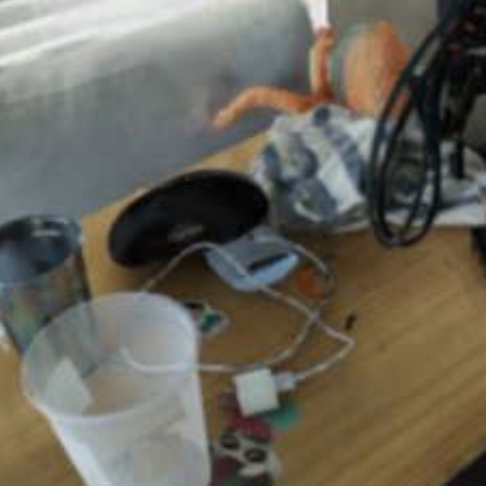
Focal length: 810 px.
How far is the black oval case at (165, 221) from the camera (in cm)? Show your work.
True span ≈ 15.8 cm
Edges: (107, 241), (264, 189)
Apparent span = √((264 − 107)² + (241 − 189)²) = 165 px
Depth = focal length × true span / apparent span = 810 × 15.8 / 165 = 77.6 cm
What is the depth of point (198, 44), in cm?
169.6
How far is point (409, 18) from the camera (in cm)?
227.4
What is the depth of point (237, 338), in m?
0.72
